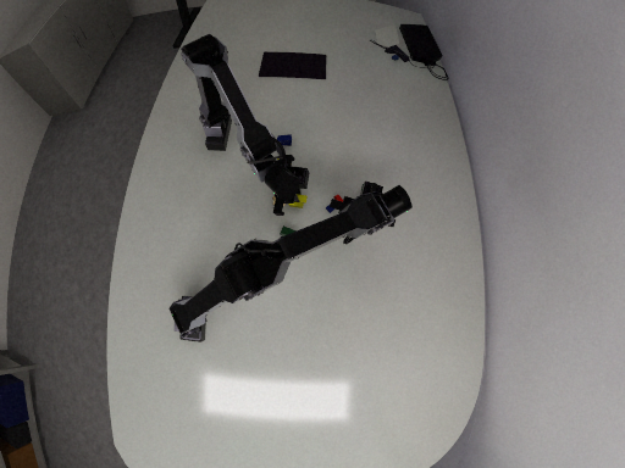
Estimate the camera's range to the point at (x=269, y=190). I need it in mm. Leave out the unit. -> 839
The point at (x=223, y=354) and the point at (x=221, y=211): distance? I need it in mm. Leave out the unit. -> 417
What depth would a depth sensor at the camera report for the point at (x=513, y=216)? I need it in mm. Leave out the unit. -> 725
Does the camera see the point at (x=381, y=51) at a greater distance than the point at (x=591, y=146)? Reply YES or NO. -> YES
